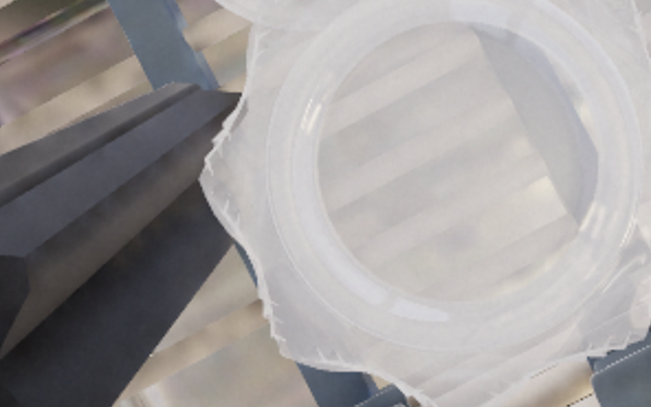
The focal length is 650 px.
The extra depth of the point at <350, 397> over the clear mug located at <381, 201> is 93 mm.
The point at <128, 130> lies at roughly 85 mm from the camera.
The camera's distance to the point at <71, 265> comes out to 64 mm.
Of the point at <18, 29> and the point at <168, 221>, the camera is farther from the point at <18, 29>.
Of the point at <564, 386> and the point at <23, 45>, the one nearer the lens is the point at <564, 386>.
